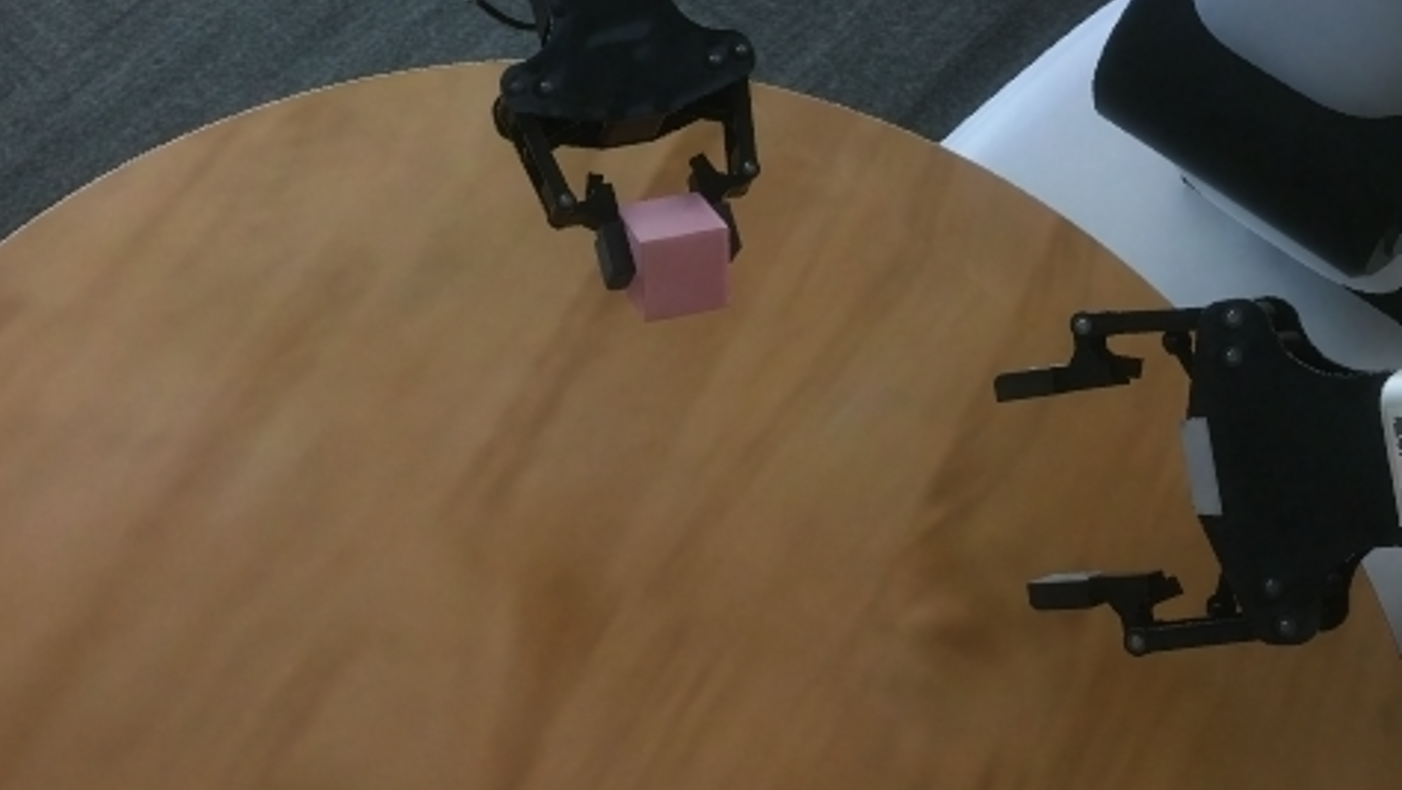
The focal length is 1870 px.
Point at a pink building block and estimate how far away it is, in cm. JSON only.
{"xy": [669, 270], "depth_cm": 60.9}
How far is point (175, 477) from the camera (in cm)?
69.9
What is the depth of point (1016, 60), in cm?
177.8
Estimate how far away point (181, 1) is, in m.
1.91
